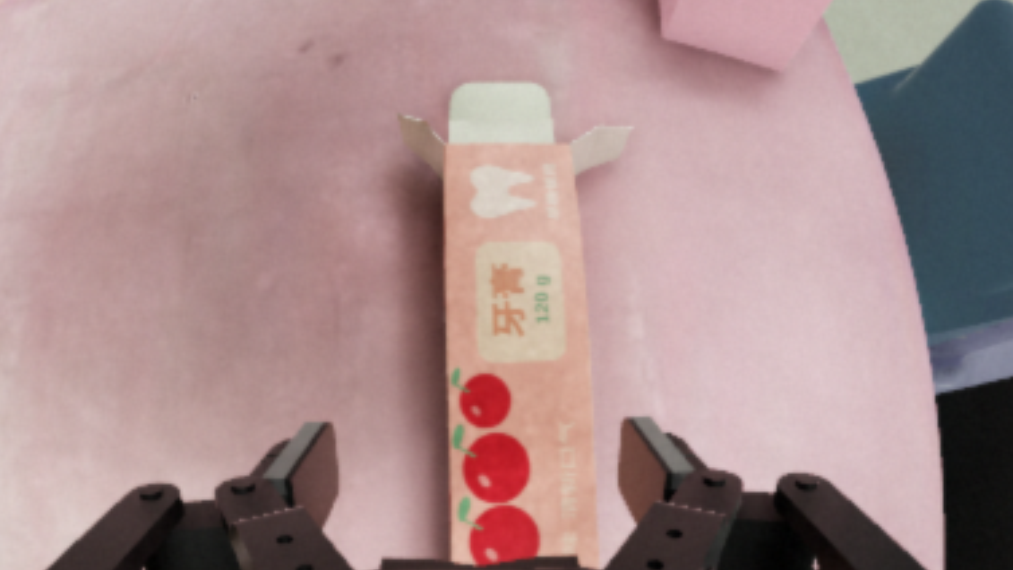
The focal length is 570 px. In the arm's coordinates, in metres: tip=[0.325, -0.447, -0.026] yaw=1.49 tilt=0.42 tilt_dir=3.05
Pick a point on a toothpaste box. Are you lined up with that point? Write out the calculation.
Toothpaste box: pixel (536, 504)
Where the gripper would land: (477, 452)
Gap right in the image ≈ 0.018 m
Gap up in the image ≈ -0.017 m
Image right, in the arm's axes = (cos(yaw), sin(yaw)) = (cos(1.49), sin(1.49)) = (0.081, 0.997)
Image up, in the arm's axes = (-sin(yaw), cos(yaw)) = (-0.997, 0.081)
Move = gap right · image right + gap up · image up = 0.018 · (0.081, 0.997) + (-0.017) · (-0.997, 0.081) = (0.018, 0.017) m
New position = tip + move = (0.325, -0.447) + (0.018, 0.017) = (0.343, -0.430) m
Length of the move = √(0.018² + 0.017²) = 0.025 m
Lined up (within 0.02 m)? 0.025 ≥ 0.02, so no
